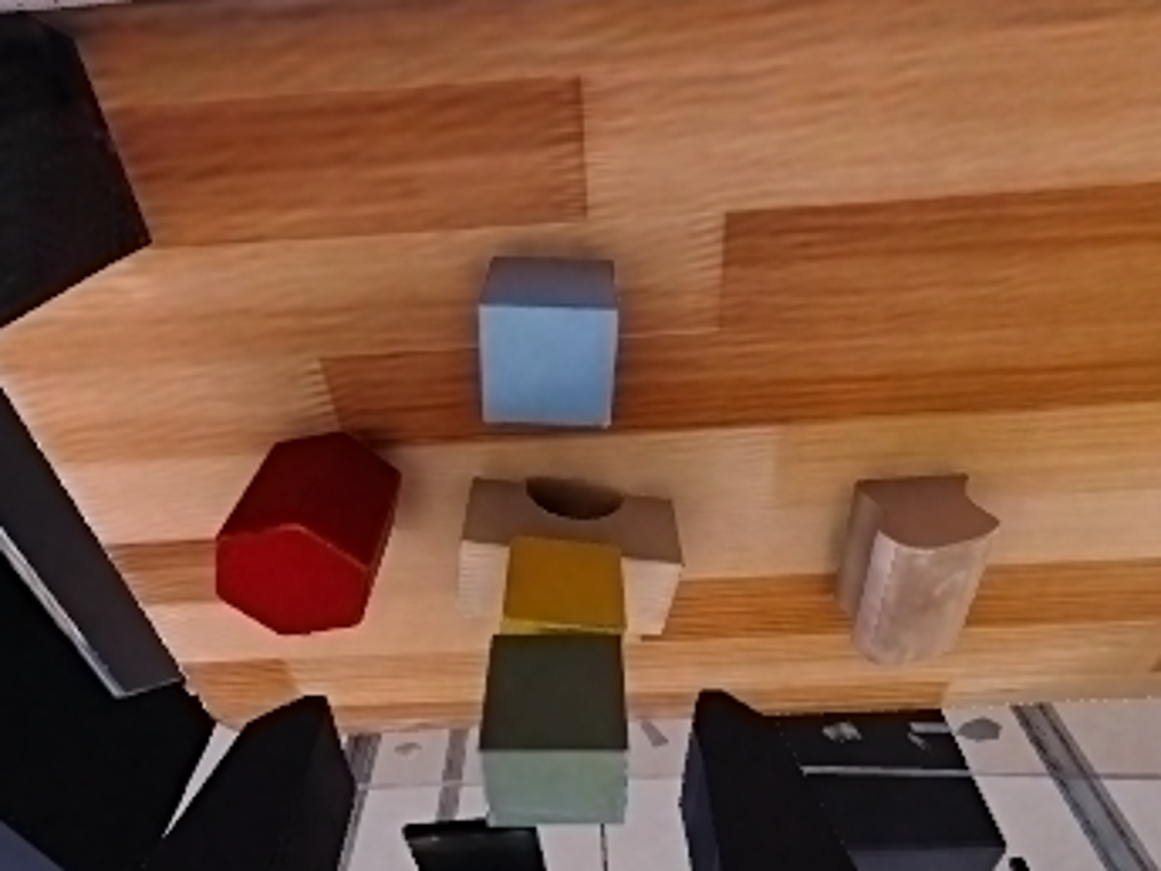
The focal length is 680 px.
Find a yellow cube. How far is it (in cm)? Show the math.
Position in the image: (545, 599)
Edges: (506, 584), (623, 594)
Apparent size = sqrt((623 - 506)^2 + (594 - 584)^2) = 117 px
True size ≈ 2.8 cm
Depth = focal length * true size / apparent size = 680 * 2.8 / 117 = 16.3 cm
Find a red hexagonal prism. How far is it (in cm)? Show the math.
Position in the image: (268, 568)
Edges: (272, 631), (336, 432)
Apparent size = sqrt((336 - 272)^2 + (631 - 432)^2) = 209 px
True size ≈ 5.5 cm
Depth = focal length * true size / apparent size = 680 * 5.5 / 209 = 17.9 cm
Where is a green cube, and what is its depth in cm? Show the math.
Position in the image: (582, 707)
Edges: (553, 635), (553, 826)
Apparent size = 826 - 635 = 191 px
True size ≈ 4.0 cm
Depth = focal length * true size / apparent size = 680 * 4.0 / 191 = 14.2 cm
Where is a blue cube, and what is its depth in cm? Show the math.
Position in the image: (531, 383)
Edges: (550, 257), (550, 425)
Apparent size = 425 - 257 = 168 px
True size ≈ 4.0 cm
Depth = focal length * true size / apparent size = 680 * 4.0 / 168 = 16.2 cm
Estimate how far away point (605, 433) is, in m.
0.195
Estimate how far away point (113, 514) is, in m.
0.213
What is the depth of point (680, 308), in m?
0.173
